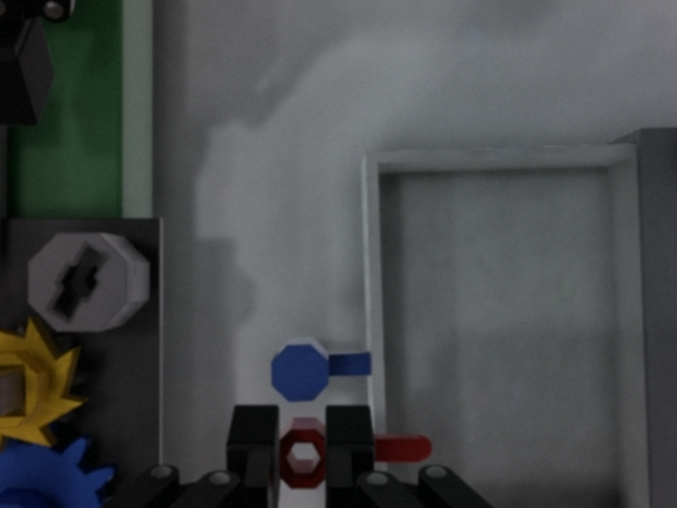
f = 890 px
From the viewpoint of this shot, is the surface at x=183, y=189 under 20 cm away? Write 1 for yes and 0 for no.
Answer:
0
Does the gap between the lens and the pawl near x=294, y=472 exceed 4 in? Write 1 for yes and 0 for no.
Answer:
1
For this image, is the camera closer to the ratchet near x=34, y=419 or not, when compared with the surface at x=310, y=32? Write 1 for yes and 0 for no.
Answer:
1
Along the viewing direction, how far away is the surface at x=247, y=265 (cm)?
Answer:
25.7 cm.
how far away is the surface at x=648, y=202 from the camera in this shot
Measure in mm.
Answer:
223 mm.
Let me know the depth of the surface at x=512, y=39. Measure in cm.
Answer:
25.9 cm.
